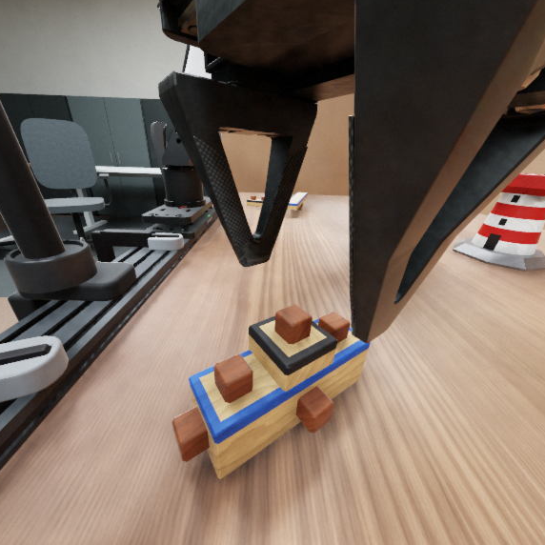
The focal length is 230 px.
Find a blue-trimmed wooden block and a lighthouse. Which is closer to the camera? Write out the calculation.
Blue-trimmed wooden block: at (235, 388), depth ~ 9.5 cm
Lighthouse: at (510, 242), depth ~ 32.2 cm
Depths: 9.5 < 32.2
Closer: blue-trimmed wooden block
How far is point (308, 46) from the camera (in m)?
0.070
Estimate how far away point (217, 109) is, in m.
0.086
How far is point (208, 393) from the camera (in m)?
0.100
